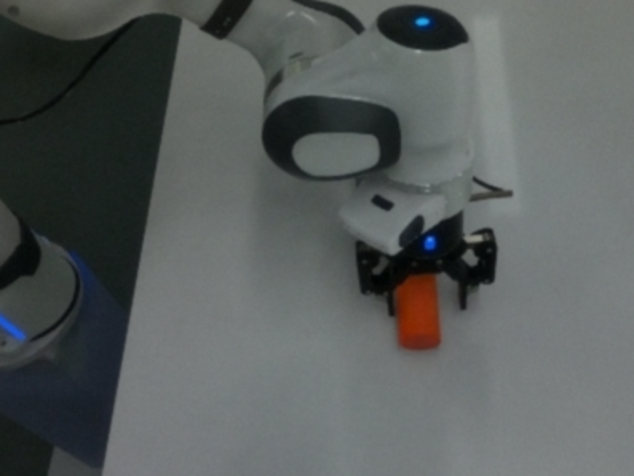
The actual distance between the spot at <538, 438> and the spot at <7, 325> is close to 69 cm.
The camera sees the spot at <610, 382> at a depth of 74 cm.
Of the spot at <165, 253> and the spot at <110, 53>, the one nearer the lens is the spot at <165, 253>.
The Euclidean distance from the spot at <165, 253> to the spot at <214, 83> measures 29 cm.
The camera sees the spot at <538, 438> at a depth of 72 cm.
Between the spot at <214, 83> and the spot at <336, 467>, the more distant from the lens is the spot at <214, 83>.
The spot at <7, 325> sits 97 cm from the camera.
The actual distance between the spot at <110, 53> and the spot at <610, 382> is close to 196 cm.
